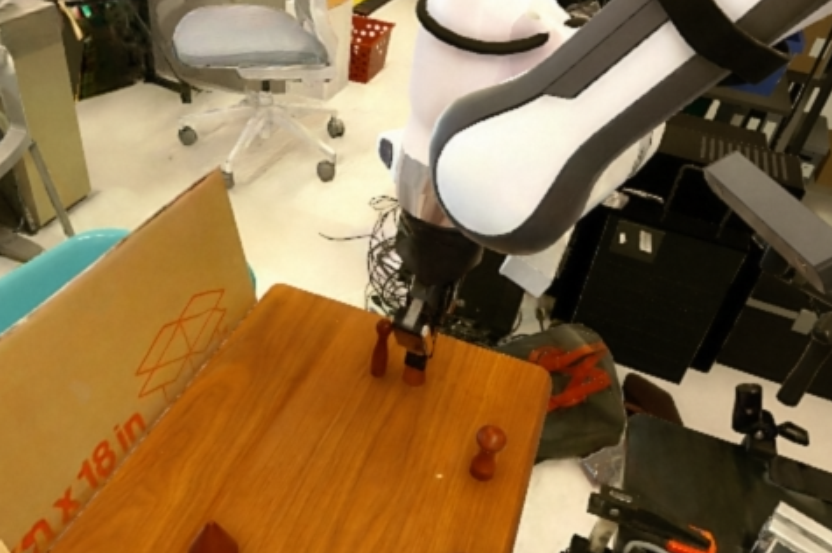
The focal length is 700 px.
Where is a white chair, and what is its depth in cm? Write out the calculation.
Pixel: (246, 28)
Edge pixels: (172, 48), (337, 48)
Size in pixels = 337 - 172 = 165 px
Actual size ≈ 51.9 cm
Depth = focal length × actual size / size in pixels = 700 × 51.9 / 165 = 220.2 cm
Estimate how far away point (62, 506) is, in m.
0.58
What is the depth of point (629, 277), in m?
1.73
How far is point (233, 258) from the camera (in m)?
0.79
